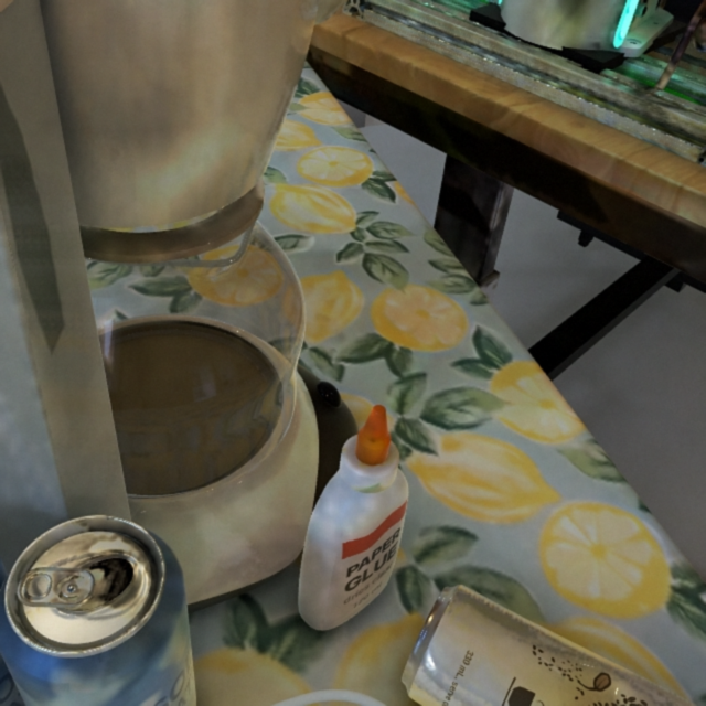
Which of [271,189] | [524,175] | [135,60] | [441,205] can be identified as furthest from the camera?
[441,205]

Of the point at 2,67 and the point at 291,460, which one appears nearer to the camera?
the point at 2,67

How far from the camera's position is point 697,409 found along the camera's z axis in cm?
162.1

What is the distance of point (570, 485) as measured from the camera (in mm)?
469

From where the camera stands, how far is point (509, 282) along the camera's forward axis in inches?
74.55

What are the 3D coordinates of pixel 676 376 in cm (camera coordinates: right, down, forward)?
(73.6, 5.4, 169.3)

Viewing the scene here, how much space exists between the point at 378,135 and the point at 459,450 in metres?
2.08

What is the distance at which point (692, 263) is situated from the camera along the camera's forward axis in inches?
28.23

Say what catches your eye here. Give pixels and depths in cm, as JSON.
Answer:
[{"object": "white glue bottle", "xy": [328, 581], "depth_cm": 34.6}]

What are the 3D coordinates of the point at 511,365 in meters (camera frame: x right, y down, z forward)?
(0.116, 0.009, 0.545)

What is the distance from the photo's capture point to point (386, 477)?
31.4 centimetres

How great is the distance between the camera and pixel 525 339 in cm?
173.9

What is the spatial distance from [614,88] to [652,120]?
0.160 ft

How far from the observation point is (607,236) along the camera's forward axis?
6.392ft

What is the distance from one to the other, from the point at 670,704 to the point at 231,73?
31.1 cm

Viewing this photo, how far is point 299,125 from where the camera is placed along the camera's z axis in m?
0.79

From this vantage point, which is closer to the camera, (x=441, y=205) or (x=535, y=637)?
(x=535, y=637)

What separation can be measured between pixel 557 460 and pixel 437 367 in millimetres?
107
